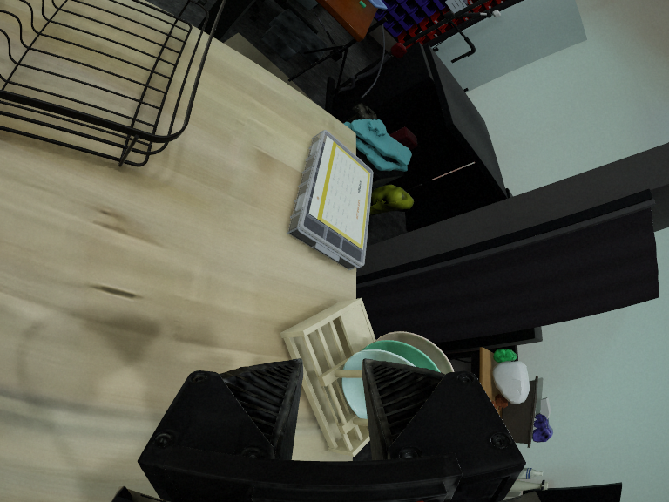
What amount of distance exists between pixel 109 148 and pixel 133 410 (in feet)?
0.877

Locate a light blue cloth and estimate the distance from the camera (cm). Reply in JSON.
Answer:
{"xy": [392, 153], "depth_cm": 146.4}

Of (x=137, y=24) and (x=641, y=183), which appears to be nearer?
(x=137, y=24)

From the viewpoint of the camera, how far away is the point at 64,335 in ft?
0.673

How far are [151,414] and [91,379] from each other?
0.219 feet

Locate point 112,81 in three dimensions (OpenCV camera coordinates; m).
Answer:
(-0.266, -0.203, 0.281)

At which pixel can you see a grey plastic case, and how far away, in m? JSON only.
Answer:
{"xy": [323, 212], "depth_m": 0.445}

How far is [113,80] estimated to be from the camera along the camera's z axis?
28.2 cm

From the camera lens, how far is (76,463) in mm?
172

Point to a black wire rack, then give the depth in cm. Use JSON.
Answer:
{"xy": [77, 114], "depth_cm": 17.4}

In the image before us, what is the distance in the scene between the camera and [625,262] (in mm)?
845

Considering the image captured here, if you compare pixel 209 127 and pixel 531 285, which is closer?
pixel 209 127

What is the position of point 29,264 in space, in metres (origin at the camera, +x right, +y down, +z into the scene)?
(-0.271, 0.012, 0.193)

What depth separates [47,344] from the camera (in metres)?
0.190

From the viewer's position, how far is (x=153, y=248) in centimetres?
29.2

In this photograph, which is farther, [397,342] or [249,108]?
[249,108]

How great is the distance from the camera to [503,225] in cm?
114.3

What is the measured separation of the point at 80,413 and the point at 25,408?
0.054m

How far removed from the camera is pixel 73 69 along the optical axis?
0.242 m

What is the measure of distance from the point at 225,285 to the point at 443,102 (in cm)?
151.2
